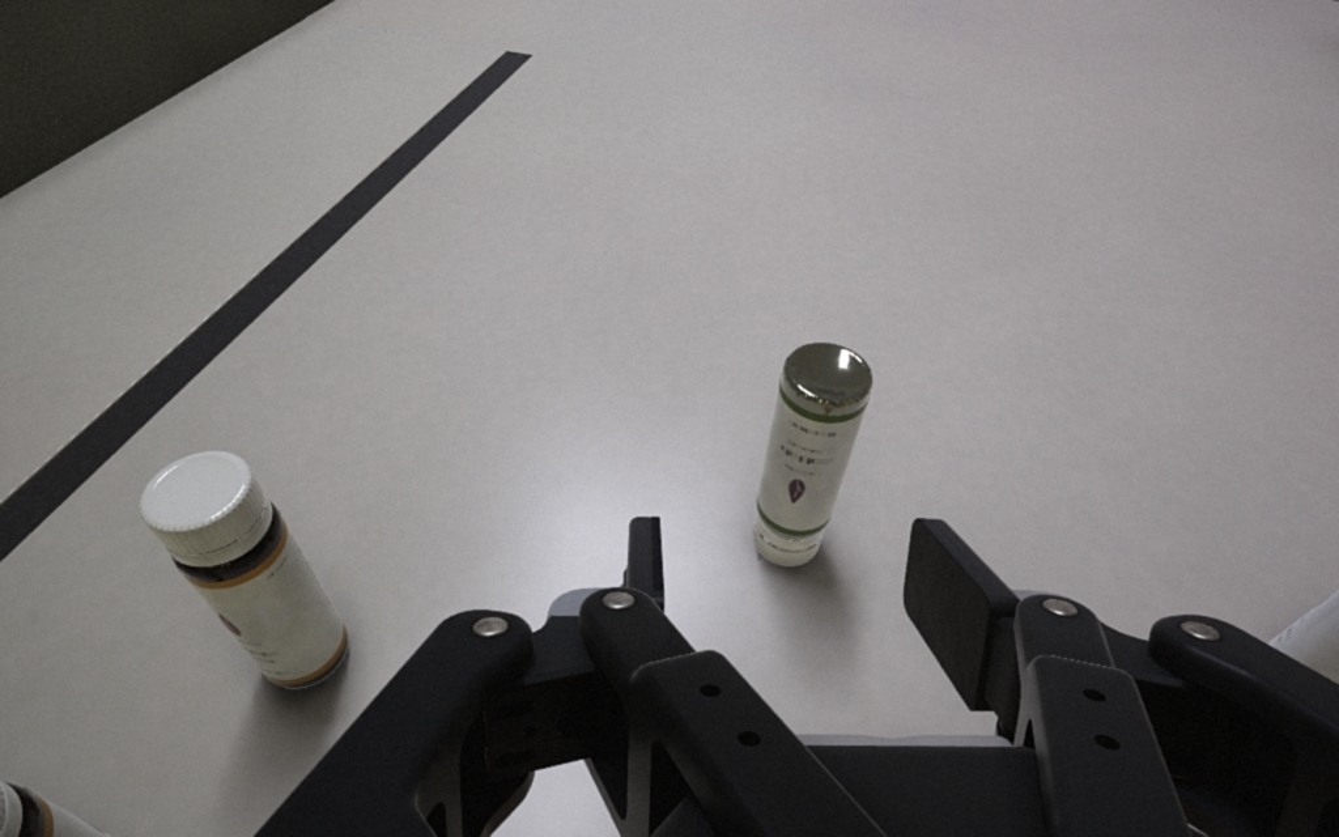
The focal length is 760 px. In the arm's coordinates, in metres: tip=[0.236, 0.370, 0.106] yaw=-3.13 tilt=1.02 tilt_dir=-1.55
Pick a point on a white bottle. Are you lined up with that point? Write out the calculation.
White bottle: at (819, 398)
Where the gripper would land if lowered straight down: (744, 691)
Error right in the image ≈ 0.013 m
Error up in the image ≈ 0.042 m
Image right, in the arm's axes = (cos(yaw), sin(yaw)) = (cos(-3.13), sin(-3.13)) = (-1.000, -0.012)
Image up, in the arm's axes = (-sin(yaw), cos(yaw)) = (0.012, -1.000)
Move = error right × image right + error up × image up = 0.013 × (-1.000, -0.012) + 0.042 × (0.012, -1.000) = (-0.012, -0.042) m
New position = tip + move = (0.236, 0.370) + (-0.012, -0.042) = (0.224, 0.328) m
Length of the move = √((-0.012)² + (-0.042)²) = 0.044 m
Lined up (within 0.02 m)? 0.044 ≥ 0.02, so no
